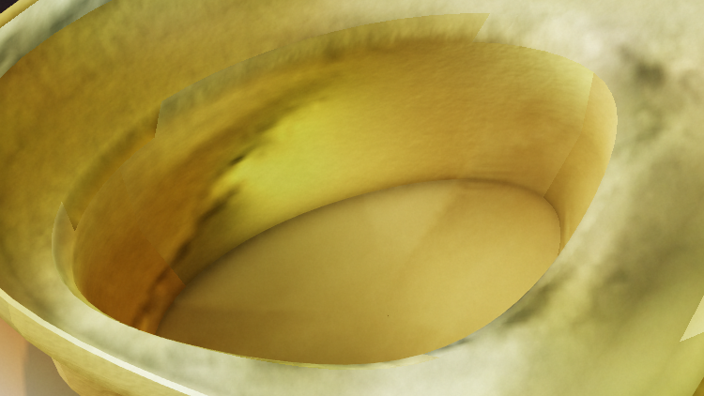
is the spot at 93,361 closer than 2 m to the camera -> Yep.
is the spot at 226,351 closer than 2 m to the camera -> Yep.
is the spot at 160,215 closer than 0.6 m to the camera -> Nope.
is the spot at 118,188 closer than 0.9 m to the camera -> Nope.
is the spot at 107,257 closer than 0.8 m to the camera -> Nope.
